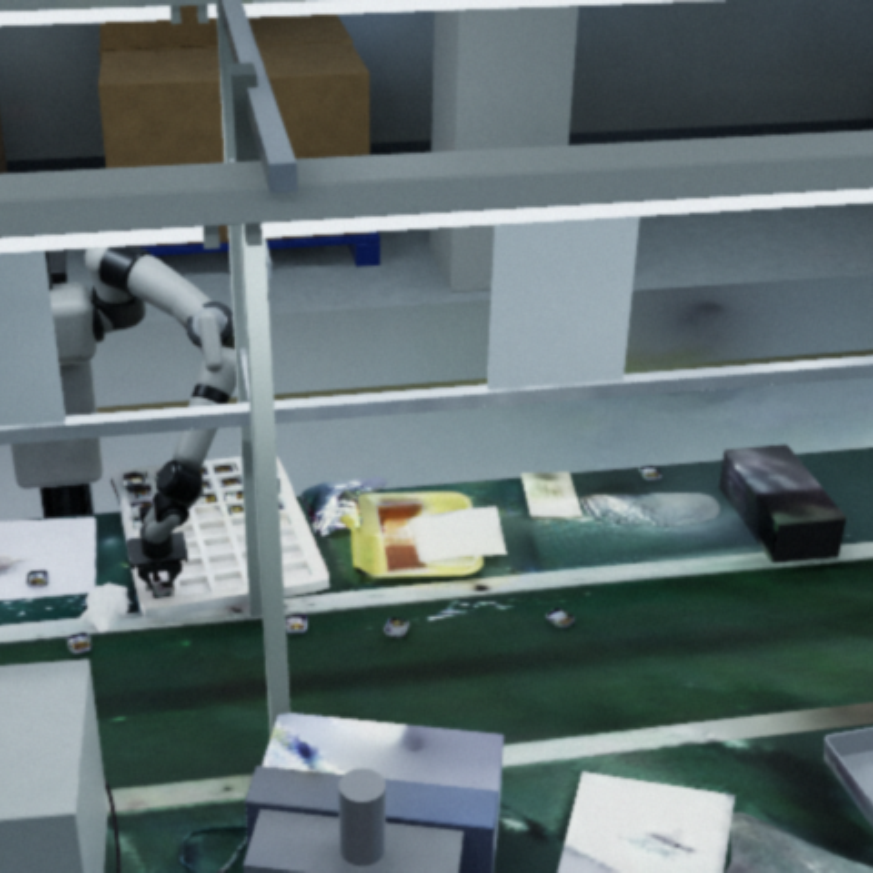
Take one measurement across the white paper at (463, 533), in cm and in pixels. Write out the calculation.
True size: about 17.3 cm
Edges: (413, 538), (501, 530)
Apparent size = sqrt((501 - 413)^2 + (538 - 530)^2) = 88 px
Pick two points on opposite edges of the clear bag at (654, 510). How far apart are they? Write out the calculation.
True size: about 27.2 cm
Edges: (586, 510), (720, 510)
Apparent size = 720 - 586 = 134 px
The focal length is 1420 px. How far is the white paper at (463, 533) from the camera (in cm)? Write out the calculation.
Depth = focal length * true size / apparent size = 1420 * 17.3 / 88 = 279.2 cm
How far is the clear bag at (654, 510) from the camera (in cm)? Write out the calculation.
Depth = focal length * true size / apparent size = 1420 * 27.2 / 134 = 288.2 cm
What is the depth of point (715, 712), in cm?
235.7
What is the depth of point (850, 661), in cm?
247.4
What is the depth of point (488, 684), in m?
2.41
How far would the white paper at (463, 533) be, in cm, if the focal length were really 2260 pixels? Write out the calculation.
Depth = focal length * true size / apparent size = 2260 * 17.3 / 88 = 444.3 cm
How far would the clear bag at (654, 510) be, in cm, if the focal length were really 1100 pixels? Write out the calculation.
Depth = focal length * true size / apparent size = 1100 * 27.2 / 134 = 223.3 cm
